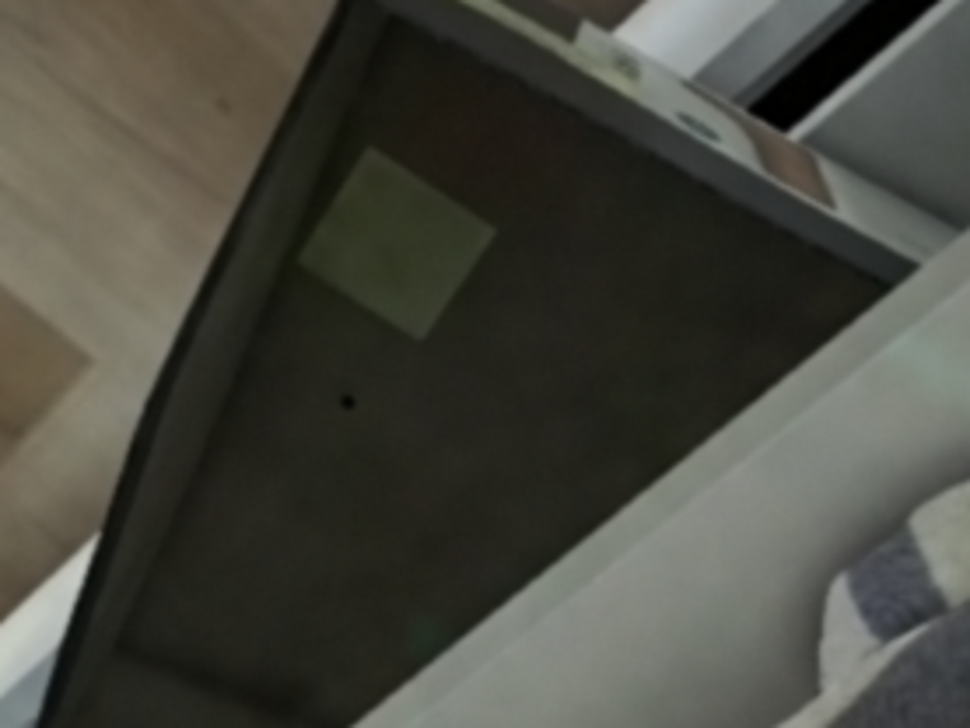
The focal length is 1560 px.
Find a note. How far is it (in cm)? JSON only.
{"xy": [393, 246], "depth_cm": 52.2}
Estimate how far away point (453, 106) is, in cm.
50.1
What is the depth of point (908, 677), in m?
0.30
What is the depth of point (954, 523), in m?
0.33
